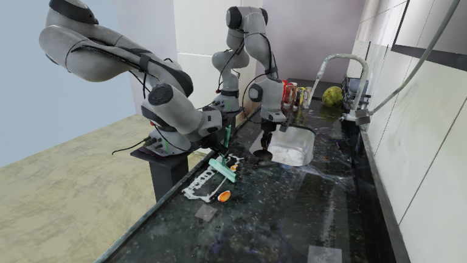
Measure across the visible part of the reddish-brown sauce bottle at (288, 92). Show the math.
Physical size ~ 14.6 cm
Edge pixels: (287, 104), (289, 84)
Size in pixels = sqrt((289 - 287)**2 + (104 - 84)**2) = 20 px
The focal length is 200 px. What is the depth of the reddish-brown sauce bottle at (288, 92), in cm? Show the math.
Distance from the camera = focal length * physical size / size in pixels = 200 * 14.6 / 20 = 146.0 cm
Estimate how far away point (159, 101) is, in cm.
49.2
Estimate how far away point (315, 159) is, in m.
0.917
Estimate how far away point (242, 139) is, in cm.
106.9
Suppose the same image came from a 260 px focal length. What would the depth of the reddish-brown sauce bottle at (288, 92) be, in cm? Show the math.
Distance from the camera = focal length * physical size / size in pixels = 260 * 14.6 / 20 = 189.8 cm
